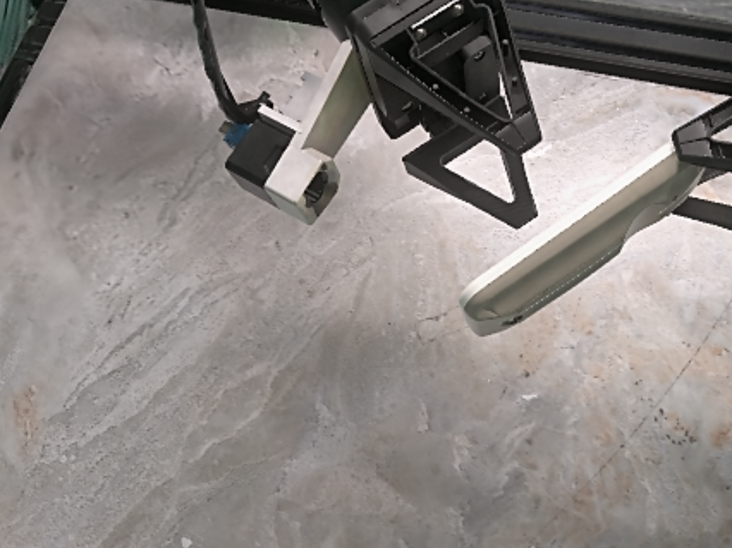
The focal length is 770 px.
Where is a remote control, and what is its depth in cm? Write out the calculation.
Position in the image: (514, 272)
Edges: (467, 323), (690, 164)
Apparent span = sqrt((690 - 467)^2 + (323 - 164)^2) = 274 px
True span ≈ 12.0 cm
Distance from the camera = focal length * true span / apparent span = 770 * 12.0 / 274 = 33.7 cm
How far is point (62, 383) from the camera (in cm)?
61.3
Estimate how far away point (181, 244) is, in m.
0.65
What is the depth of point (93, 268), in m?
0.65
